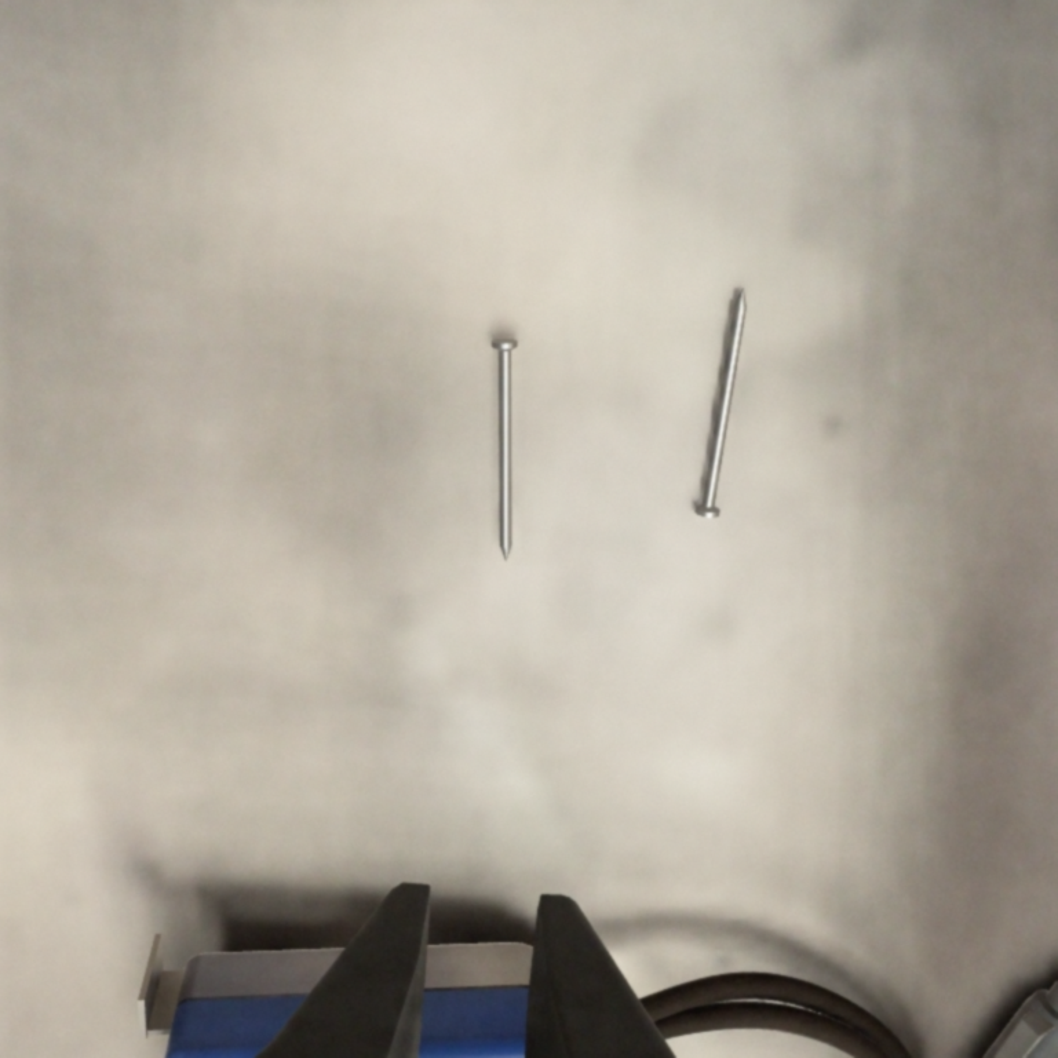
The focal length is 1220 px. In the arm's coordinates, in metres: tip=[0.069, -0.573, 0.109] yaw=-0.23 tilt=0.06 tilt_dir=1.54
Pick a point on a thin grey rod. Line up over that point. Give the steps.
Thin grey rod: pixel (506, 351)
Going straight down, the gripper lands at: (504, 618)
Error right in the image ≈ -0.003 m
Error up in the image ≈ 0.040 m
Image right, in the arm's axes = (cos(yaw), sin(yaw)) = (cos(-0.23), sin(-0.23)) = (0.974, -0.228)
Image up, in the arm's axes = (-sin(yaw), cos(yaw)) = (0.228, 0.974)
Move = error right × image right + error up × image up = -0.003 × (0.974, -0.228) + 0.040 × (0.228, 0.974) = (0.006, 0.040) m
Goal = tip + move = (0.069, -0.573) + (0.006, 0.040) = (0.075, -0.533) m
Length of the move = √(0.006² + 0.040²) = 0.040 m
Already lined up (within 0.02 m)? 0.040 ≥ 0.02, so no
